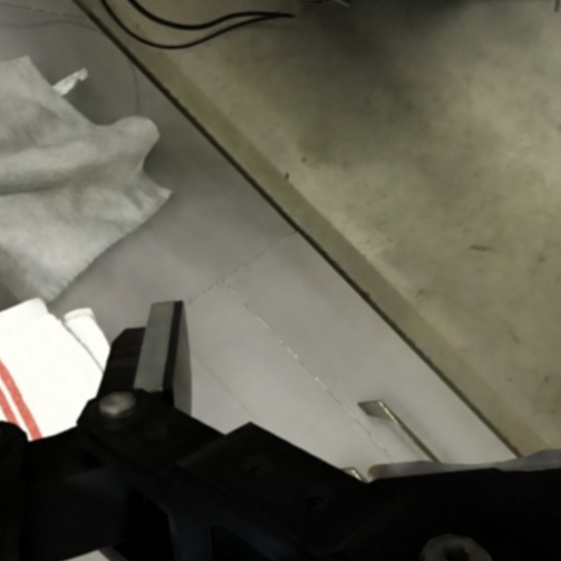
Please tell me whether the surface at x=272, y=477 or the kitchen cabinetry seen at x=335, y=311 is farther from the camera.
The kitchen cabinetry seen at x=335, y=311.
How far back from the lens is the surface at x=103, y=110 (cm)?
About 111.5 cm.
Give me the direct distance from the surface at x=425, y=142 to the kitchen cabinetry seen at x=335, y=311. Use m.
About 0.381 m.
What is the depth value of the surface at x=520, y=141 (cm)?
About 131.9 cm.
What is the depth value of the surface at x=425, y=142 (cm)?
About 136.4 cm.
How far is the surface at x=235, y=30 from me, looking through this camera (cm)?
About 141.1 cm.
